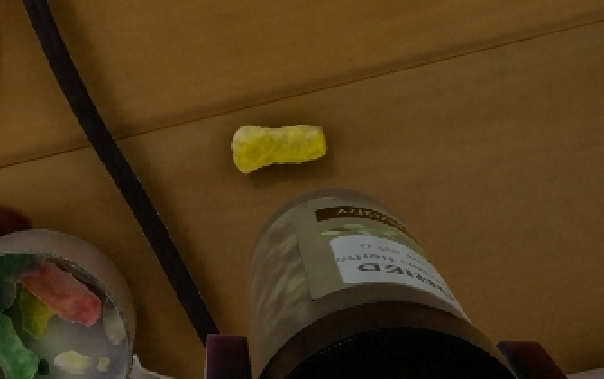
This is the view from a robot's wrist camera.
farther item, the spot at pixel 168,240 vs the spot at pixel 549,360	the spot at pixel 168,240
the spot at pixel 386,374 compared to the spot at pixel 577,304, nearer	the spot at pixel 386,374
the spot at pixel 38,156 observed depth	0.303 meters
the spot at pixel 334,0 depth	0.299 meters
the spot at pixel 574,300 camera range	0.326 meters
